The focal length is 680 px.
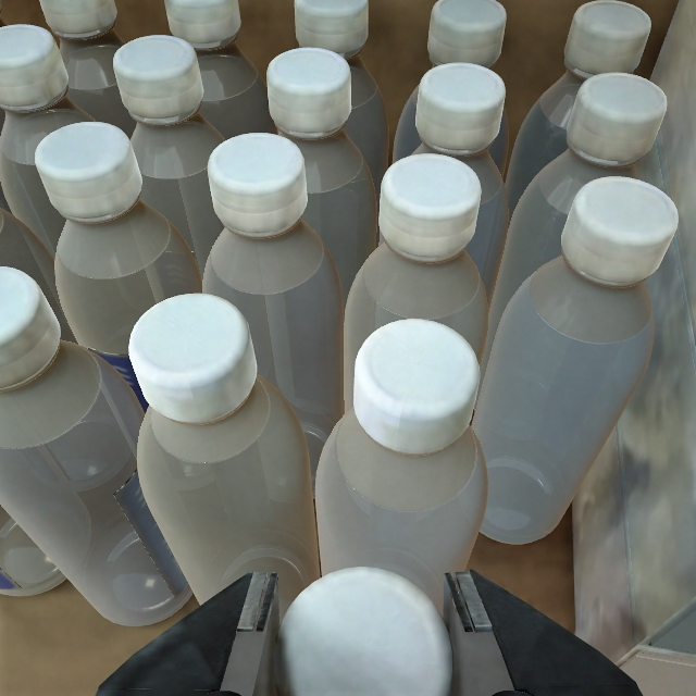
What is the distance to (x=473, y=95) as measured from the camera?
24.6 cm

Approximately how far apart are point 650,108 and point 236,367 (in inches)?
6.90

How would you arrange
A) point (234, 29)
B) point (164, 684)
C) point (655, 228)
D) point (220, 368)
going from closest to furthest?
1. point (164, 684)
2. point (220, 368)
3. point (655, 228)
4. point (234, 29)

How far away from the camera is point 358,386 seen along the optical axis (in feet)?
0.562

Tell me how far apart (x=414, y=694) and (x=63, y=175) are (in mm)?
187

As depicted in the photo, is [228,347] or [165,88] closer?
[228,347]

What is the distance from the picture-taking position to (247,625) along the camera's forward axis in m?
0.112

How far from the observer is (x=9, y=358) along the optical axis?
0.601 feet

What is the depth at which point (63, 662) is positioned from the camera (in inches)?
12.58

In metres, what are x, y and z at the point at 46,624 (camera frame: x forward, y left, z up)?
(0.330, 0.146, -0.134)

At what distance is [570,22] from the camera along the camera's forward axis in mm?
317

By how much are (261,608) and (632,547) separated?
195 millimetres

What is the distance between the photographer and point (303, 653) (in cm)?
11.7

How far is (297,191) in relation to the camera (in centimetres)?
22.4

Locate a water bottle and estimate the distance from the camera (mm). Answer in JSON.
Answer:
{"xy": [583, 382], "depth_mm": 238}

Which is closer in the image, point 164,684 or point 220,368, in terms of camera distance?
point 164,684

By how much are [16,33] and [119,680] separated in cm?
26.6

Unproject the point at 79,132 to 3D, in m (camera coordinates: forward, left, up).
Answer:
(0.233, 0.092, 0.074)
